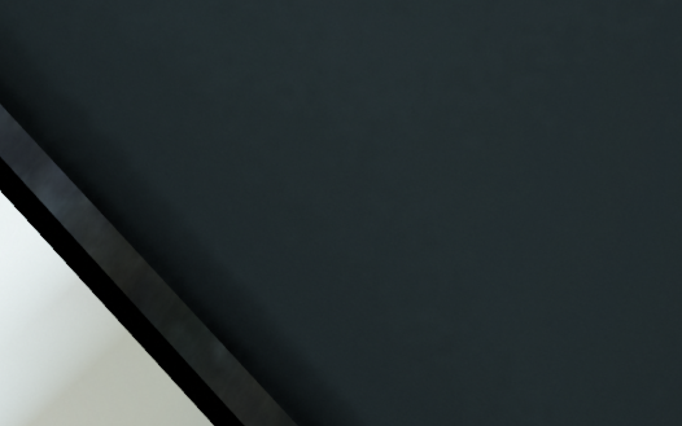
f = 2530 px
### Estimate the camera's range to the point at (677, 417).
3.91 meters

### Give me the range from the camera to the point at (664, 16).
3.49 meters

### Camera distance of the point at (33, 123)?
4.00 meters

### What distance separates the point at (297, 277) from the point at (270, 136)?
0.27 meters

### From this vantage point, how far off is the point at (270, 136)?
3.86 meters

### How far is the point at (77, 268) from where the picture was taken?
4.03 meters

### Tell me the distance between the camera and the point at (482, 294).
3.90 meters

